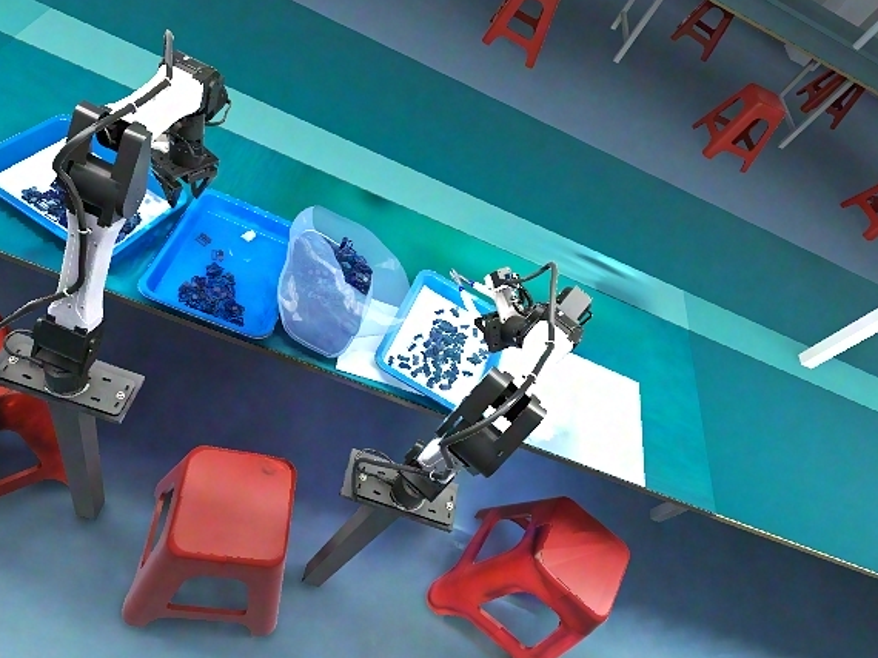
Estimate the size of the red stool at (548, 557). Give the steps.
Real size ≈ 45.3 cm
Opposite edges: (486, 633), (586, 511)
Size in pixels = √((586 − 486)² + (633 − 511)²) = 158 px
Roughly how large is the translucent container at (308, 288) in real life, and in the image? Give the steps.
Real size ≈ 27.9 cm
Opposite edges: (285, 261), (405, 321)
Size in pixels = √((405 − 285)² + (321 − 261)²) = 134 px
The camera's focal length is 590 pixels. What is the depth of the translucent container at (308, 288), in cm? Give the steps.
Distance from the camera = focal length × real size / size in pixels = 590 × 27.9 / 134 = 122.8 cm
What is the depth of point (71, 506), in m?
1.55
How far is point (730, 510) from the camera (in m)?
1.40
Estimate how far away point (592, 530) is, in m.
1.56
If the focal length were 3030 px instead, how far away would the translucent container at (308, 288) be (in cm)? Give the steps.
Distance from the camera = focal length × real size / size in pixels = 3030 × 27.9 / 134 = 630.9 cm
